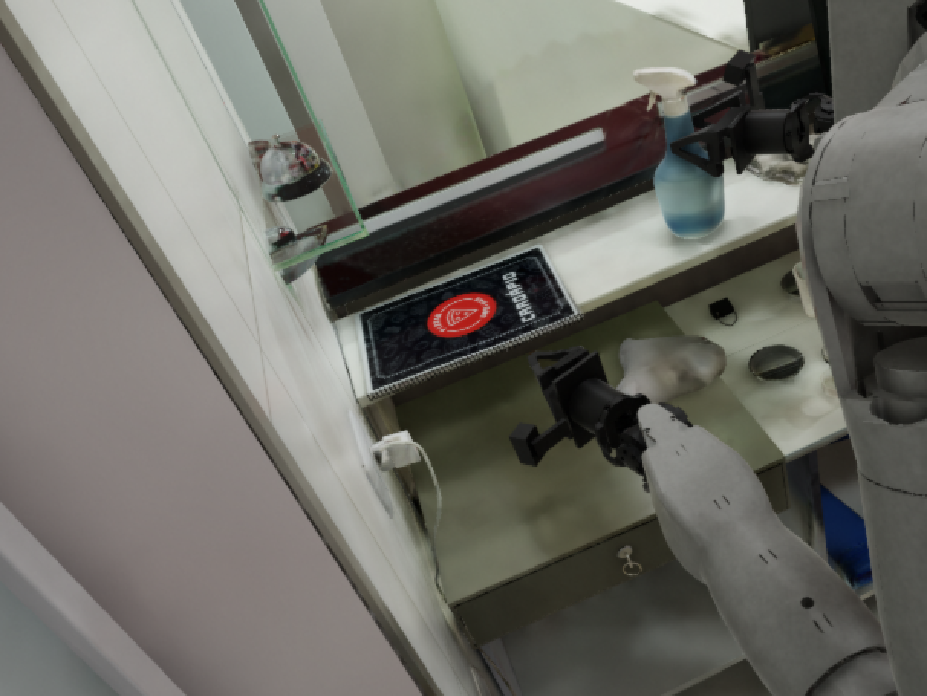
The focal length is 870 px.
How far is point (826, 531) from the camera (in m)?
1.608
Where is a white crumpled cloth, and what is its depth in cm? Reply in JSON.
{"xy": [678, 363], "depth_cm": 129.3}
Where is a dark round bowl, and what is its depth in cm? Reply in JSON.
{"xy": [782, 363], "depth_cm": 142.8}
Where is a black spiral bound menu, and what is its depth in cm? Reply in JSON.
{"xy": [516, 299], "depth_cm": 125.1}
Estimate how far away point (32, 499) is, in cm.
52.5
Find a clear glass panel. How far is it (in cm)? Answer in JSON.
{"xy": [228, 40], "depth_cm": 80.6}
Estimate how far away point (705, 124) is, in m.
1.205
